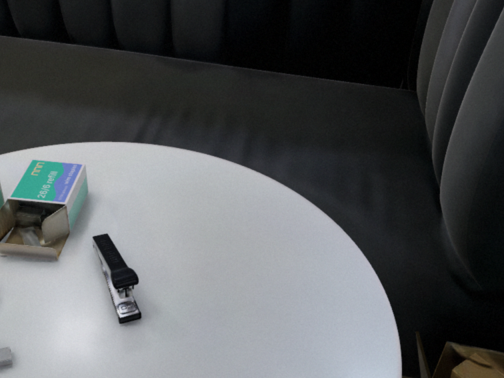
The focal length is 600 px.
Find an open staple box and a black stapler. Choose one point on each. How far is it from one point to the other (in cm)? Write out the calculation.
Open staple box: pixel (57, 184), depth ≈ 54.6 cm
Black stapler: pixel (123, 293), depth ≈ 45.9 cm
Difference in the image plane ≈ 11.7 cm
Depth difference = 54.6 - 45.9 = 8.7 cm
Distance = √(difference in the image plane² + depth difference²) = √(11.7² + 8.7²) = 14.6 cm
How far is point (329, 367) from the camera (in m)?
0.443
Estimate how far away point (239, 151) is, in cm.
83.3
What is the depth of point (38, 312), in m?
0.473
